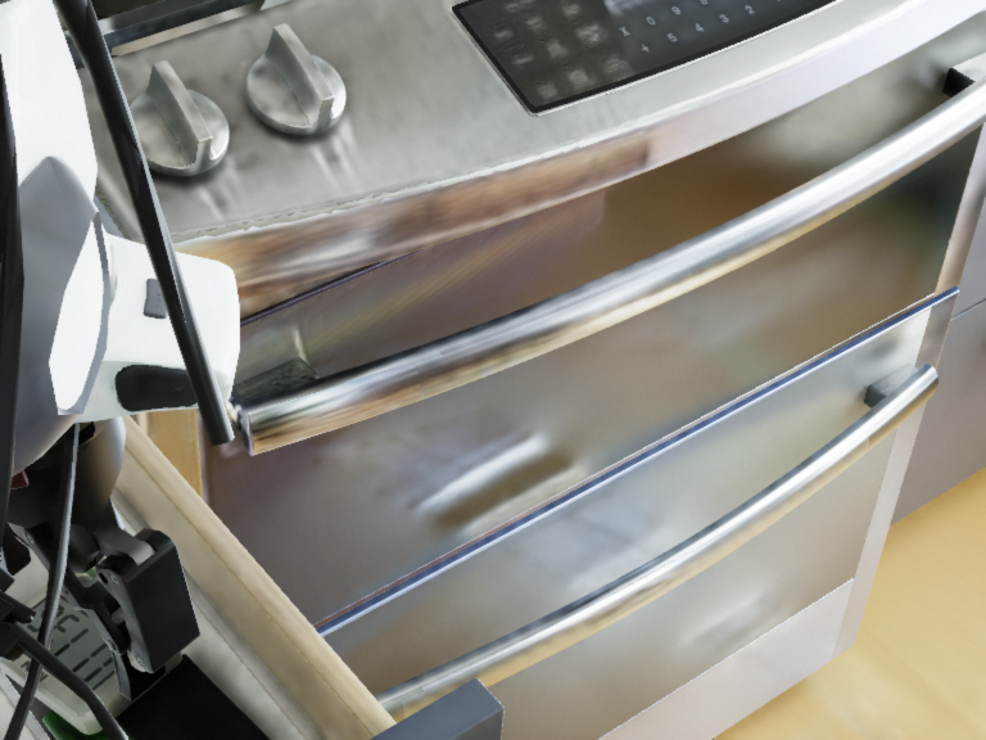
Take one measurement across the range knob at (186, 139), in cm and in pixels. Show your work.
Physical span ~ 5.2 cm
Endpoints: (138, 97), (215, 165)
Span in pixels = sqrt((215 - 138)**2 + (165 - 97)**2) = 103 px
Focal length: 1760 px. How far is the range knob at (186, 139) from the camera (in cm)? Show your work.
Depth = focal length * physical span / span in pixels = 1760 * 5.2 / 103 = 88.9 cm
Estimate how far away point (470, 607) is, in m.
1.261
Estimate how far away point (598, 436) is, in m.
1.243
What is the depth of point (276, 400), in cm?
95.0
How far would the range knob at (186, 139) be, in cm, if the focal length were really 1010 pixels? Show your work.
Depth = focal length * physical span / span in pixels = 1010 * 5.2 / 103 = 51.0 cm
